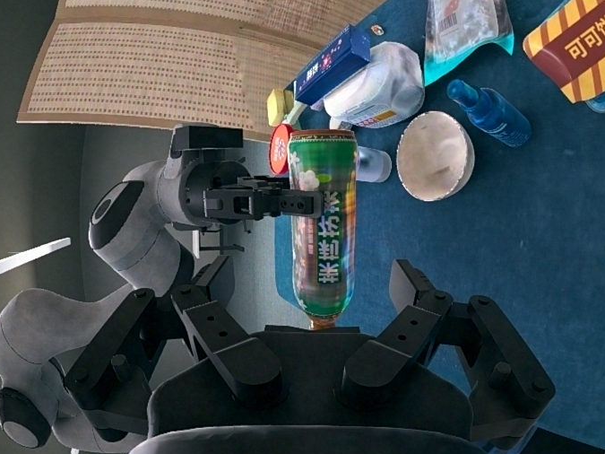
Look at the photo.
**The dark blue long box @ [315, 74] and the yellow sponge @ [273, 109]: which of them is farther from the lens?**
The yellow sponge

**Please report the distance between the lens and point [478, 95]. Use inches.**
7.6 inches

**does the tea bottle @ [323, 239] sit closer to the lens than the round bowl @ [436, 163] does
Reply YES or NO.**
YES

**how far apart the dark blue long box @ [315, 74] and the yellow sponge @ [273, 109]
Use inches.**
17.3 inches

**distance camera point [442, 189]
Use inches.**
13.9 inches

**Compute the depth of point [237, 125] in camera coordinates. Use inches.**
36.0 inches

**Give the 3D distance separating the round bowl @ [436, 163] and point [199, 158]. Use inches.**
12.7 inches

**Where along the depth axis is point [199, 158], counting from the camera in inches?**
12.5 inches

